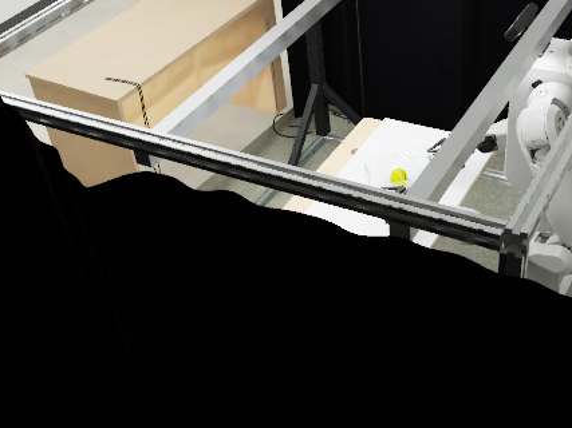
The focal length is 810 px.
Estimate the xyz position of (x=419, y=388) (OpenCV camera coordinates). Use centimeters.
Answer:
(24.9, 32.5, 150.7)

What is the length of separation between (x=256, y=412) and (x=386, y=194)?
23.30 inches

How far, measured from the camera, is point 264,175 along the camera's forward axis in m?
1.823

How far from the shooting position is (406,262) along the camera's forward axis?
1.327m

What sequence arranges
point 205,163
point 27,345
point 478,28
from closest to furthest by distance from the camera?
point 205,163
point 27,345
point 478,28

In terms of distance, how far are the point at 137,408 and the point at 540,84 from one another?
4.860ft

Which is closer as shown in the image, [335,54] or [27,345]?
[27,345]

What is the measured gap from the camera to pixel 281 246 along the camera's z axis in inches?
57.02

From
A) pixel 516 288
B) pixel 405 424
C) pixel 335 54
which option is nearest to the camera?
pixel 516 288

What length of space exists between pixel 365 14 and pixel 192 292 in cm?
278.2

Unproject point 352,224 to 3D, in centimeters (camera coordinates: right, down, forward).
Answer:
(24.1, 3.6, 292.2)

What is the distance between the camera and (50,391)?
302.5 centimetres

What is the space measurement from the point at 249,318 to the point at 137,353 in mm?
327

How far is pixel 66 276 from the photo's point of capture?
2.184 m

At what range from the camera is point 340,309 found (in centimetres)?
147.4

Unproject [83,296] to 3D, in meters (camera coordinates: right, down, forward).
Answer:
(-0.532, 0.217, 2.129)

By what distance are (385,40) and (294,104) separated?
0.751 metres

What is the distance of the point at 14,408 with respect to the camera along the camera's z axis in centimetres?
308.6

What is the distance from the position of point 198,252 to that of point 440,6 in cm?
271.6

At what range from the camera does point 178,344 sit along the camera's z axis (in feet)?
5.973

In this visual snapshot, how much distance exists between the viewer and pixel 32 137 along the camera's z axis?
171.1 cm

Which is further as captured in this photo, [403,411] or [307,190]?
[307,190]

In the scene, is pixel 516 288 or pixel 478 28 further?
pixel 478 28
